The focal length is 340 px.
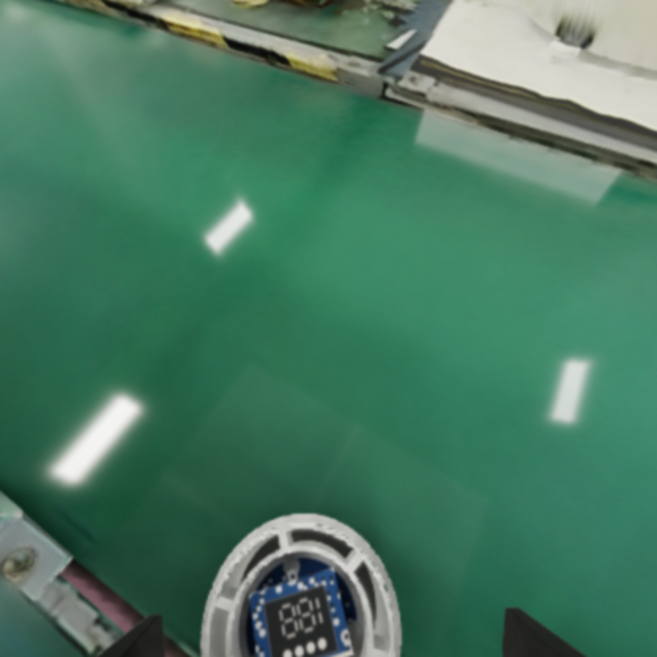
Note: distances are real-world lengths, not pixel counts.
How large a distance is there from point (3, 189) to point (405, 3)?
0.458 meters

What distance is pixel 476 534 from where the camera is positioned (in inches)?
5.57

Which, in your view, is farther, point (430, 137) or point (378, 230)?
point (430, 137)

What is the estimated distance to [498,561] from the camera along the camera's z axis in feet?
0.447

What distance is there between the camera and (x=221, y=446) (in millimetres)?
159

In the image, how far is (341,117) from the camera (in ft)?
1.003

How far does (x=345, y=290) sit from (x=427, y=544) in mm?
138

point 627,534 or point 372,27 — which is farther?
point 372,27

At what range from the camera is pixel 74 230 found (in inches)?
9.13

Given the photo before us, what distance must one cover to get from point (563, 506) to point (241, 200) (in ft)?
0.854

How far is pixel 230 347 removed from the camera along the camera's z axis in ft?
0.614

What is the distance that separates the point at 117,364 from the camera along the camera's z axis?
181mm

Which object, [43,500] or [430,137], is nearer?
[43,500]

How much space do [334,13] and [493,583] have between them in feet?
1.751

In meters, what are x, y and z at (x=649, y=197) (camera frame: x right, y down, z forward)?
(0.234, -0.094, 0.256)

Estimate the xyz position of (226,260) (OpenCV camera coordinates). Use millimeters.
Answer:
(-66, -42, 220)

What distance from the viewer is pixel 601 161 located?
0.918 ft

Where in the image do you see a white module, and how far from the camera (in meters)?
(287, 583), 0.094 meters
